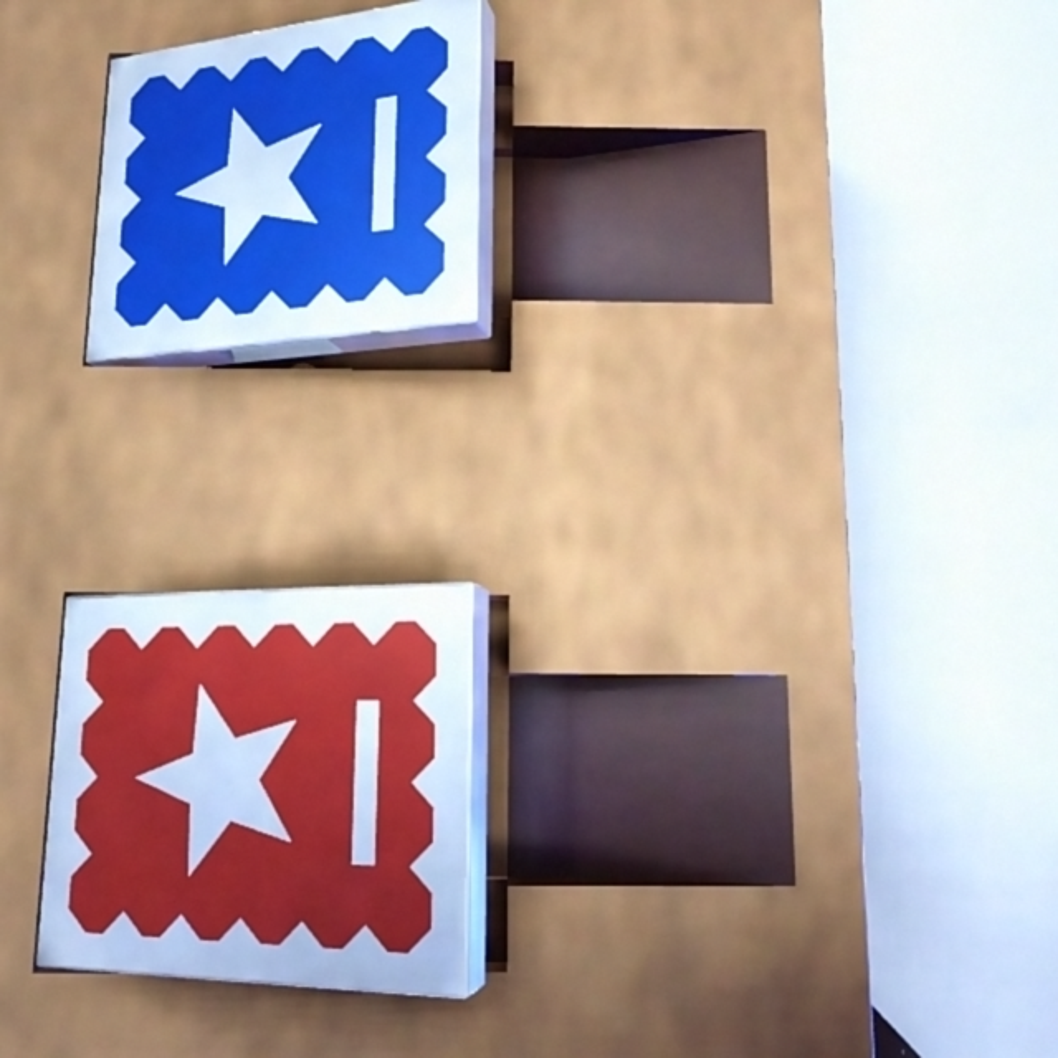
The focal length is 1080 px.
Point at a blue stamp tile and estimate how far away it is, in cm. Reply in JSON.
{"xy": [376, 144], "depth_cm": 7.9}
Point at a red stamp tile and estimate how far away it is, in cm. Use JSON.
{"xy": [271, 825], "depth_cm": 7.2}
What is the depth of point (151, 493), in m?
0.081
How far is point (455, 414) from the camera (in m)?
0.083
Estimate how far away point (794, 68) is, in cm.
8.9
